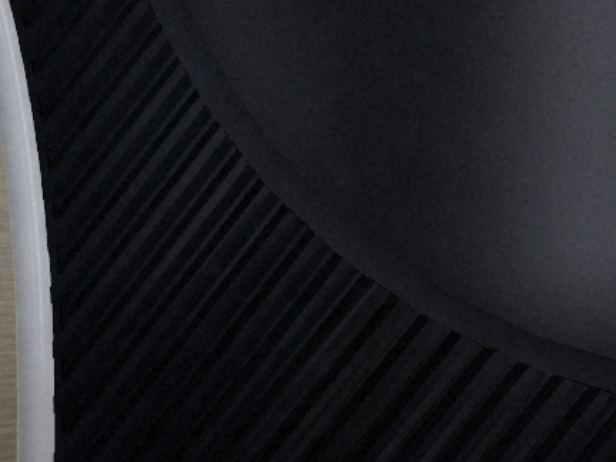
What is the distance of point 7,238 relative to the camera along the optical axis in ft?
0.850

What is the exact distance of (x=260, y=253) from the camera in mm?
42

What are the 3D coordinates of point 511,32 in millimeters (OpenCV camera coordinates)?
(12, -12, 42)

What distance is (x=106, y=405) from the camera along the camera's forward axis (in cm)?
4.4

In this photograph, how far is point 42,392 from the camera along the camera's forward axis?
1.73 inches

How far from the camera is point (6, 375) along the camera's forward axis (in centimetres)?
26.1

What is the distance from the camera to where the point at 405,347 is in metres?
0.042

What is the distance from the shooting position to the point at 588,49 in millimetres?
41

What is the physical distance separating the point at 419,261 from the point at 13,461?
26.1cm

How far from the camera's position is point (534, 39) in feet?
0.136

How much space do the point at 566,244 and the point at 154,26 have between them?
2.8cm

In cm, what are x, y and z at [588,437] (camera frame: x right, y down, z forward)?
(1.7, 1.2, 4.1)

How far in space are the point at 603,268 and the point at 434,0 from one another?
19 mm

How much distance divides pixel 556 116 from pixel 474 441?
2.0 centimetres

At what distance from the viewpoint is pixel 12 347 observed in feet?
0.859

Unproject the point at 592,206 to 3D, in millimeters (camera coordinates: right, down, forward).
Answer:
(17, -1, 41)

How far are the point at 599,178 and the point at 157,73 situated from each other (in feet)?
0.089
